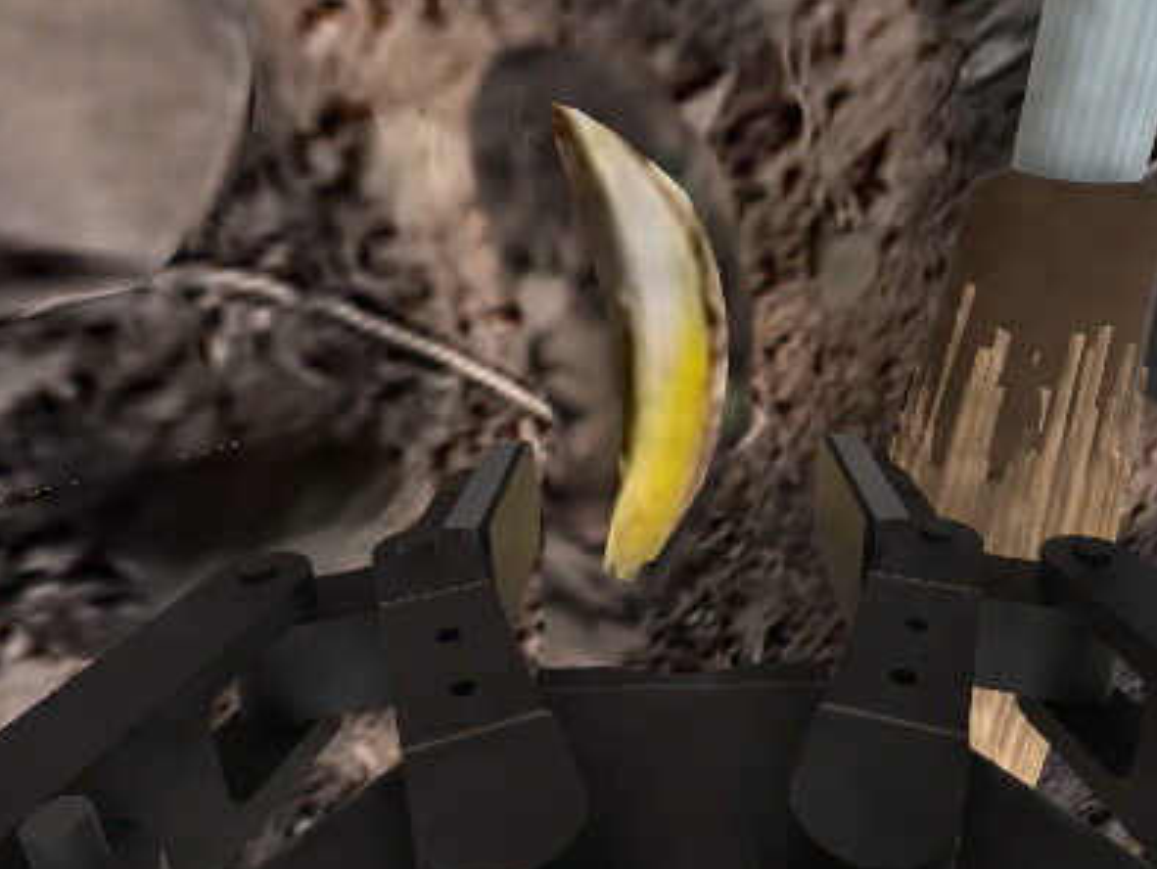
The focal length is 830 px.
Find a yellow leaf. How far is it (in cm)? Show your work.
Position in the image: (679, 324)
Edges: (631, 144), (674, 530)
Apparent span = √((674 - 631)² + (530 - 144)²) = 388 px
Real span ≈ 9.6 cm
Depth = focal length · real span / apparent span = 830 · 9.6 / 388 = 20.5 cm
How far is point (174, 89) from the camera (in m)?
0.09
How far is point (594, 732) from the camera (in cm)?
7.8
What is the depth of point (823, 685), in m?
0.08
